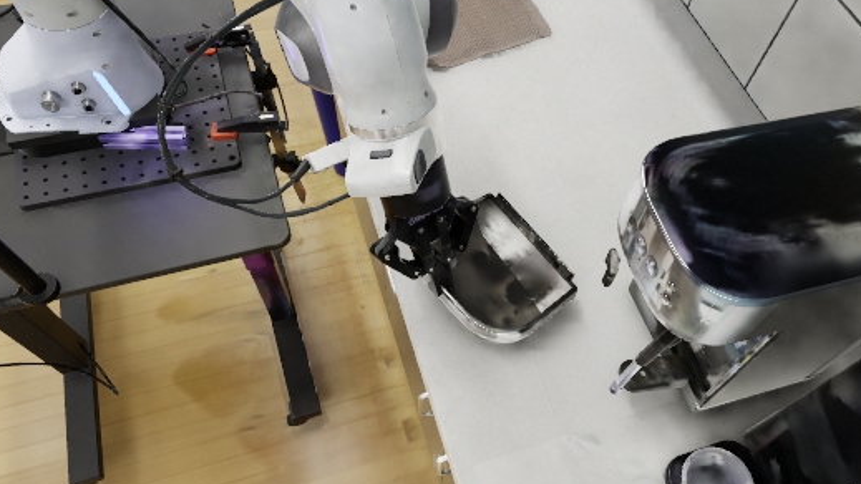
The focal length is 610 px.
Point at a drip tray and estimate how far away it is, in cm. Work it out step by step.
Position in the image: (510, 309)
Opposite edges: (451, 315), (539, 235)
Size in the image = sqrt((539 - 451)**2 + (315 - 235)**2) = 119 px
Actual size ~ 14.9 cm
Depth = focal length * actual size / size in the image = 610 * 14.9 / 119 = 76.4 cm
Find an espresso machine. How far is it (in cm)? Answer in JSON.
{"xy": [792, 247], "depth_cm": 46.8}
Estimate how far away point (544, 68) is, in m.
0.977
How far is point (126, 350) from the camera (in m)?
1.578
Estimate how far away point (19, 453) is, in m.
1.438
